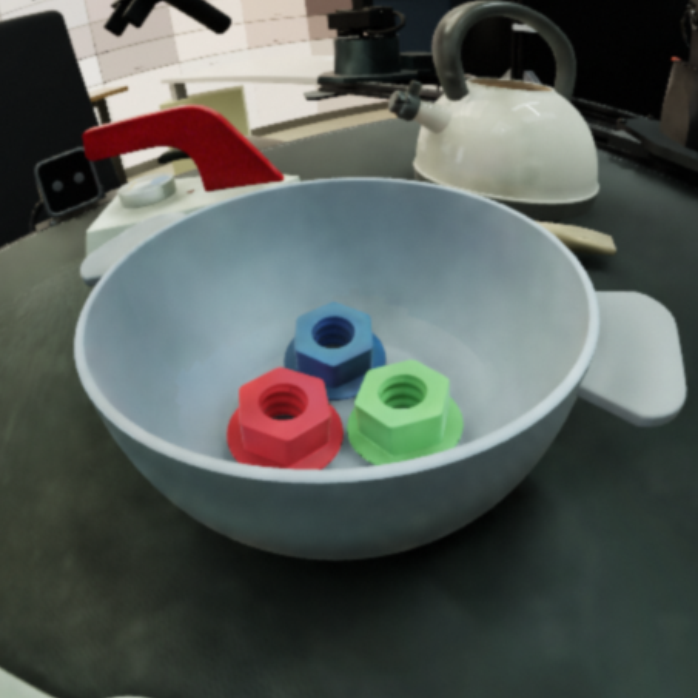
est. distance the spot at pixel (234, 644) to the red nut at (305, 395) (m): 0.066
d(the spot at pixel (267, 342), the spot at pixel (607, 202)) (m): 0.255
nearer item, the spot at pixel (267, 342) vs the red nut at (305, 395): red nut at (305, 395)
